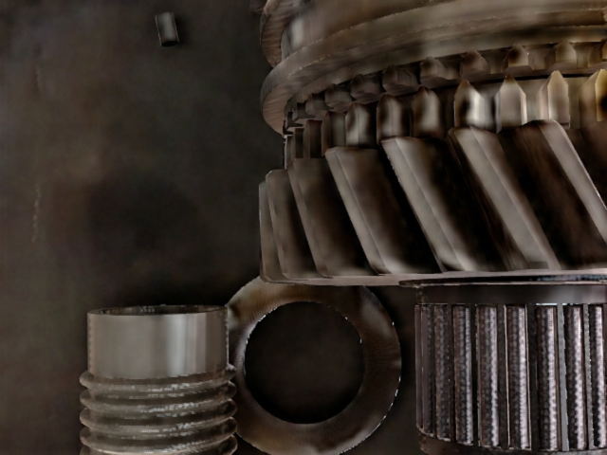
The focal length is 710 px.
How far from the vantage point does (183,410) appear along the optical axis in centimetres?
15.0

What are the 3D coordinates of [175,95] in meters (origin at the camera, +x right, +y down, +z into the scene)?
(-0.034, -0.035, 0.186)

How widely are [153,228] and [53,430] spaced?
0.058 meters

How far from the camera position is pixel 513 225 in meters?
0.085

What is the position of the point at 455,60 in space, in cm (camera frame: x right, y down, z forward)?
(2.1, -2.3, 9.7)

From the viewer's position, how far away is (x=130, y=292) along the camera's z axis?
0.603ft

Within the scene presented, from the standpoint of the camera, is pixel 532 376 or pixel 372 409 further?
pixel 372 409

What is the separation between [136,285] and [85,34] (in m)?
0.068

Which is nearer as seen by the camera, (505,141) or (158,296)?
(505,141)

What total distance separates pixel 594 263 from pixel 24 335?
14.7 centimetres

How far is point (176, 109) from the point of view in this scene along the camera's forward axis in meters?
0.186

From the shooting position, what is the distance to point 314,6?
11.2cm

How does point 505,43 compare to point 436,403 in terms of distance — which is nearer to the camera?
point 505,43

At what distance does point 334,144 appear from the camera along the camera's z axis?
107mm

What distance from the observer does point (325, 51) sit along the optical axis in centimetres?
10.3

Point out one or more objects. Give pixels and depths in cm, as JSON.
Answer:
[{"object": "metal pin", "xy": [167, 24], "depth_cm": 18.2}, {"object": "ribbed metal sleeve", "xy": [168, 406], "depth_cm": 14.8}]

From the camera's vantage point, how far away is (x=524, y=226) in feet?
0.279

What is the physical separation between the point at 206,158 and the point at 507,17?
10.9 centimetres
